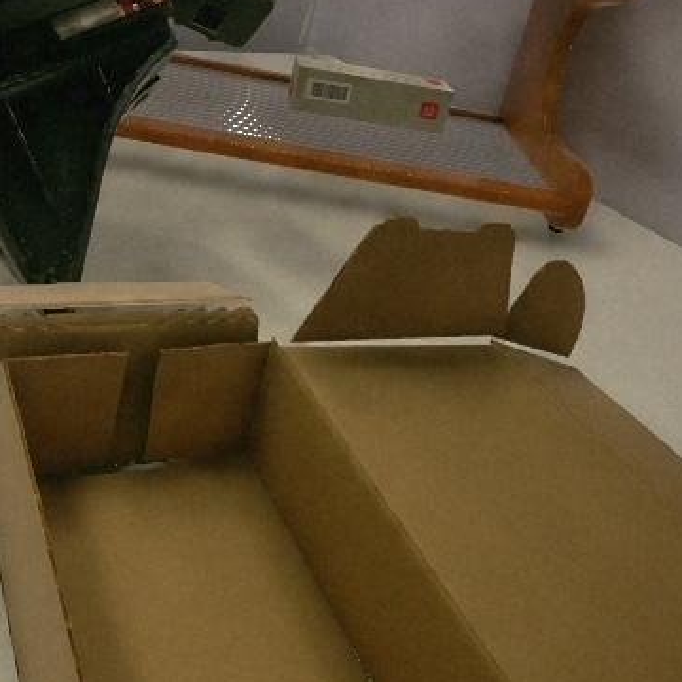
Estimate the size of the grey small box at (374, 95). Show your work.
Actual span: about 11.3 cm
Edges: (290, 82), (448, 108)
Span in the image = sqrt((448 - 290)^2 + (108 - 82)^2) = 160 px
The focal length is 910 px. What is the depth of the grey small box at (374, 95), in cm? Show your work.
Depth = focal length * actual span / span in the image = 910 * 11.3 / 160 = 64.3 cm
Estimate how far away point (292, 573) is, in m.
0.281
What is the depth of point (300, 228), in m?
0.512
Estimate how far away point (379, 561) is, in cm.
24.4
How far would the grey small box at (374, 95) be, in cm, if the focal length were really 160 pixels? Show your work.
Depth = focal length * actual span / span in the image = 160 * 11.3 / 160 = 11.3 cm
